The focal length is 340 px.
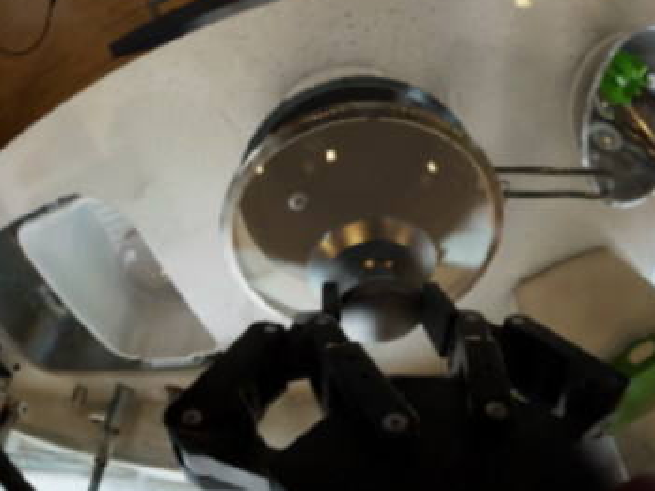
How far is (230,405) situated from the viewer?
7.8cm

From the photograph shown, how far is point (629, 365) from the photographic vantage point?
0.244 meters

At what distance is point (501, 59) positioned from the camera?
0.258 metres

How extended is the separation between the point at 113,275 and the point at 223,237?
628mm

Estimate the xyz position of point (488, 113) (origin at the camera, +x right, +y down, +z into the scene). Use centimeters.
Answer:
(16.0, -12.9, 29.3)

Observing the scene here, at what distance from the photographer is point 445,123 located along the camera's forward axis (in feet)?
0.497

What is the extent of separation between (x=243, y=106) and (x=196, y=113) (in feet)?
0.156

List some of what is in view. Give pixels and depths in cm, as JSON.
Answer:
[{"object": "glass pot lid", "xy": [435, 205], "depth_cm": 16.7}]

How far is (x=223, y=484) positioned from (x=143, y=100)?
327 millimetres

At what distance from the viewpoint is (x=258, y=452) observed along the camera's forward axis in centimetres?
7.2

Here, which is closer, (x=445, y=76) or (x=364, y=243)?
(x=364, y=243)

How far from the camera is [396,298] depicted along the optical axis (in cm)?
14.9

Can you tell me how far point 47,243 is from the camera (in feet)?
1.619

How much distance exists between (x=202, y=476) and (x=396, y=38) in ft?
1.031

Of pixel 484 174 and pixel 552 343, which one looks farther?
pixel 484 174

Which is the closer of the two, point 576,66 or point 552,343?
point 552,343

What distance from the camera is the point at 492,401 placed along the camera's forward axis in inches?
2.84

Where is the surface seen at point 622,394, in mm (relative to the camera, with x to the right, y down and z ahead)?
(89, 47, 69)
